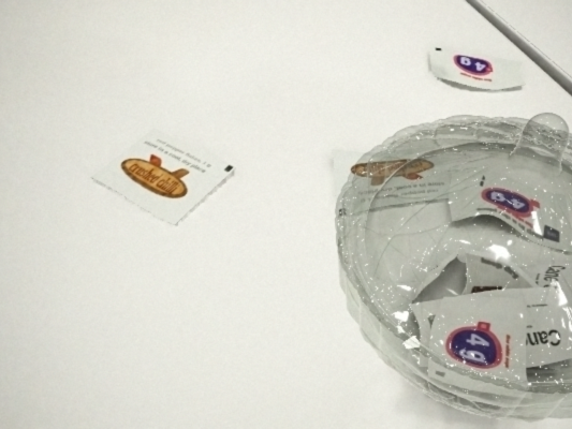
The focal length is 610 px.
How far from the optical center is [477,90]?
366 millimetres

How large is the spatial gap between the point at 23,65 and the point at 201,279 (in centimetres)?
21.4

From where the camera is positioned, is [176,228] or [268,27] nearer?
[176,228]

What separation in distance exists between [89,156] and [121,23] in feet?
0.444

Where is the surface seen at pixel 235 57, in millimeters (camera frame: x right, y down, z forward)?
(-33, -102, 395)

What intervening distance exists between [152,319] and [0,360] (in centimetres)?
6.3

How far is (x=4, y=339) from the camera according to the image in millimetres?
262

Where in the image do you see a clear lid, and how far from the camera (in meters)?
(481, 262), 0.188 meters

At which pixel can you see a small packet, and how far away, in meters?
(482, 74), 0.370 meters

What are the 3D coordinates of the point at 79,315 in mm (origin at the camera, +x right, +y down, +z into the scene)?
(-90, 44, 268)

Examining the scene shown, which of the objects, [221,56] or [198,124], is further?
[221,56]

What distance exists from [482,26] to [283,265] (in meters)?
0.241

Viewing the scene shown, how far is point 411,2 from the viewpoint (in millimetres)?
435

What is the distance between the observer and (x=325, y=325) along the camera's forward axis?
0.857ft

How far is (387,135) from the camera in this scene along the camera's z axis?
341mm

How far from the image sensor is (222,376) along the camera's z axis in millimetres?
247

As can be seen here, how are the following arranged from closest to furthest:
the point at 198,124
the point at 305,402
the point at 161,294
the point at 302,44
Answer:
1. the point at 305,402
2. the point at 161,294
3. the point at 198,124
4. the point at 302,44

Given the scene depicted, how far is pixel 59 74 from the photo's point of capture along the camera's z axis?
15.26 inches

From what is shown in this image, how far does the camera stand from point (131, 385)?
9.67 inches
